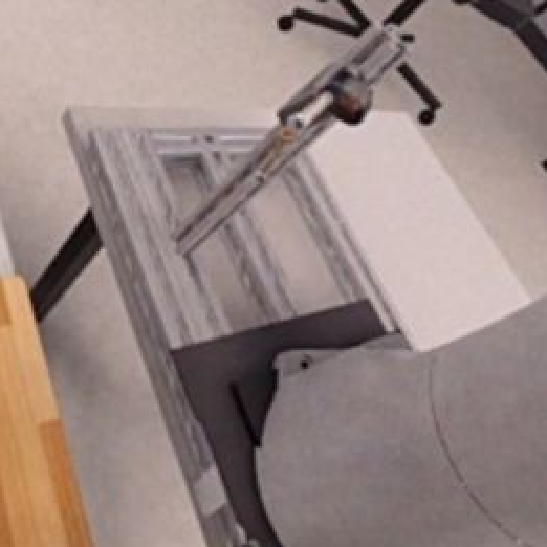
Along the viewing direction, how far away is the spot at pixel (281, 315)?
around 51.6 cm
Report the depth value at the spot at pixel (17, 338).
around 37.8 cm
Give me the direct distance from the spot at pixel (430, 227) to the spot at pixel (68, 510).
around 56.6 cm
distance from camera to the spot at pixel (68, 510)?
around 35.9 cm
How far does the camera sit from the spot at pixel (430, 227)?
around 78.1 cm
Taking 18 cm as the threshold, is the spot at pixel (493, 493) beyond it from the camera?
yes
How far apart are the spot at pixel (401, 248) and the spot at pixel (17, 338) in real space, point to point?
around 47.3 cm
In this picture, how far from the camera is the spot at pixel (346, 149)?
around 75.5 cm
